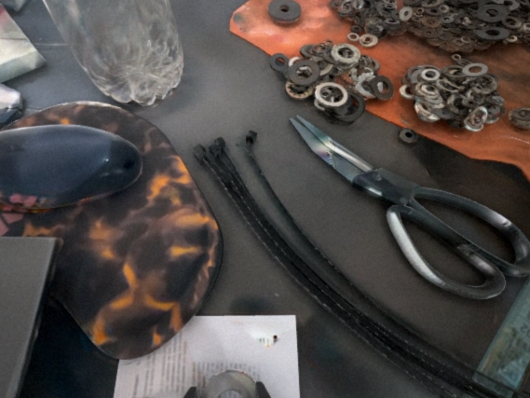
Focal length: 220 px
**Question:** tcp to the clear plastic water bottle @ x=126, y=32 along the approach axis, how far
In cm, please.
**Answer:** 5.5

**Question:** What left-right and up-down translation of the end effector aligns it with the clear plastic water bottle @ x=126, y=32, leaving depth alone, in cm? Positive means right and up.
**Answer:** -6.4, 19.7

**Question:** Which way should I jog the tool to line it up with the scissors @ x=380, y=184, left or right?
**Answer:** right

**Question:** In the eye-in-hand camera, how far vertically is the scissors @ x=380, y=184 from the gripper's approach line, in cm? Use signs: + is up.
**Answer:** 10.2

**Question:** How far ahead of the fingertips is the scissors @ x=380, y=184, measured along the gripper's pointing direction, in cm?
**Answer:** 6.7

